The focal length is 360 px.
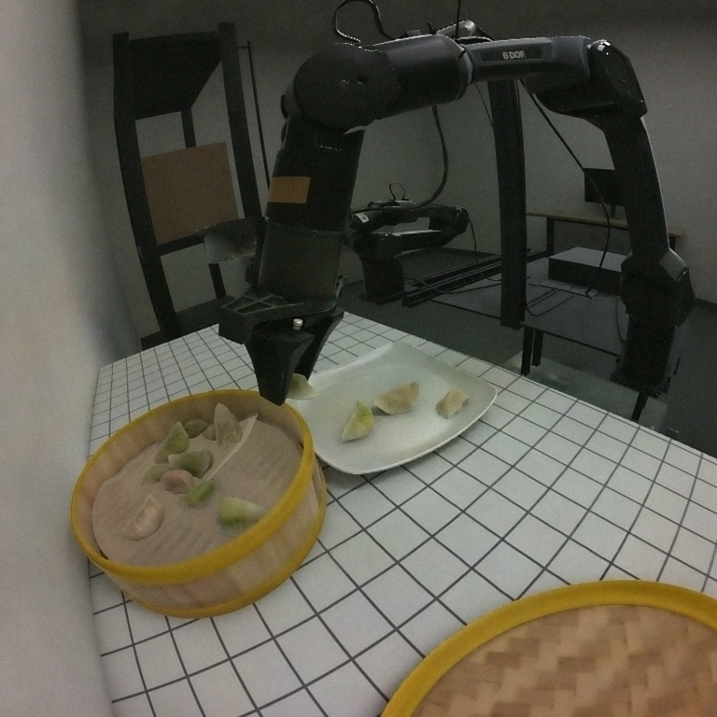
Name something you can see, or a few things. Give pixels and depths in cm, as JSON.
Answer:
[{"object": "beige dumpling", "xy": [223, 419], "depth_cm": 38.5}, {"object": "bamboo steamer basket", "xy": [235, 567], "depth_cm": 21.3}, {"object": "green dumpling", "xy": [206, 496], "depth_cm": 30.3}]

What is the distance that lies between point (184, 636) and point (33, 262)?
59.2 centimetres

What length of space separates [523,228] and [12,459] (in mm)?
819

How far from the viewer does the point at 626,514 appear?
24.2 cm

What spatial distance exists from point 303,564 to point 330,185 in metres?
0.290

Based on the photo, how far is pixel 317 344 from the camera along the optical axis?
282 mm

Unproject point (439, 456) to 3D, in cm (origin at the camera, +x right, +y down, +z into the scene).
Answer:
(8.7, 10.5, 36.8)

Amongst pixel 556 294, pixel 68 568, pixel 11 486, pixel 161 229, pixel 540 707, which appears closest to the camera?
pixel 540 707

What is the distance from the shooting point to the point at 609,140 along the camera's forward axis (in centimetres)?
26.6

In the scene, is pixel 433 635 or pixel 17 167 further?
pixel 17 167

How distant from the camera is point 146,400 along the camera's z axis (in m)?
0.556

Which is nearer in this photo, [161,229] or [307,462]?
[307,462]

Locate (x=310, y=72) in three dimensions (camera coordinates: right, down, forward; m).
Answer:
(-0.028, -0.164, 0.157)

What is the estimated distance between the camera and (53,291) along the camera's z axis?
504mm

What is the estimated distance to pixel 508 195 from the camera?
58.6 cm

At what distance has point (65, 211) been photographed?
2.461 feet

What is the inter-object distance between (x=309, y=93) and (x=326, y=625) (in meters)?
0.355

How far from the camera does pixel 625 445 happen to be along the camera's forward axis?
31.8cm
